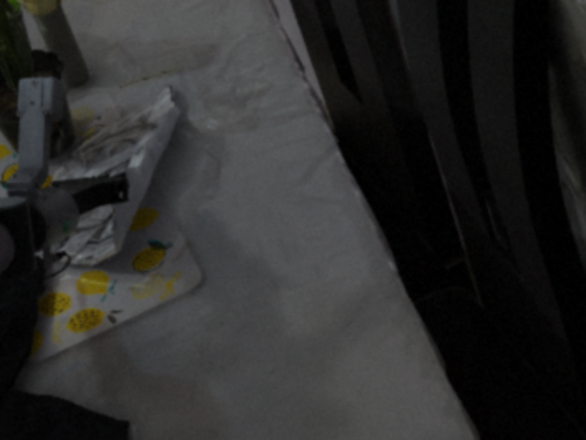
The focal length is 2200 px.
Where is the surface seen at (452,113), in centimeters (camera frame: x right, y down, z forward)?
(17.8, -11.8, 244.9)

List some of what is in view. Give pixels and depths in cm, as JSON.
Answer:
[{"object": "black pot", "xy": [5, 120], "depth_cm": 263.5}]

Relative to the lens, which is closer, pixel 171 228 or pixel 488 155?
pixel 488 155

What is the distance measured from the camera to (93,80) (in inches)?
110.32

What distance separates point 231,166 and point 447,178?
0.26 meters

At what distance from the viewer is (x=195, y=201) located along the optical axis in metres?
2.56

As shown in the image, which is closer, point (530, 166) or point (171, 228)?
point (530, 166)

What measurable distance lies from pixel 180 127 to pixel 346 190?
27.9cm

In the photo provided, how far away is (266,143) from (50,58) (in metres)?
0.30

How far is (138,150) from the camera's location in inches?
103.78

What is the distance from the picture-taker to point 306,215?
8.138 feet

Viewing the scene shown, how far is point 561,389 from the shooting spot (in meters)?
2.58

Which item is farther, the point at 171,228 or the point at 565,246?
the point at 171,228

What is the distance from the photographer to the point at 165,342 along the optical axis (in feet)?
7.82

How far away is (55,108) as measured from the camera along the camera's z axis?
7.519 ft

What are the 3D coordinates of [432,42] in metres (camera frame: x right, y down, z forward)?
(0.153, -0.195, 2.409)

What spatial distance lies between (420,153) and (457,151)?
11.90 inches

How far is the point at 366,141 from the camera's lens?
2.96 meters
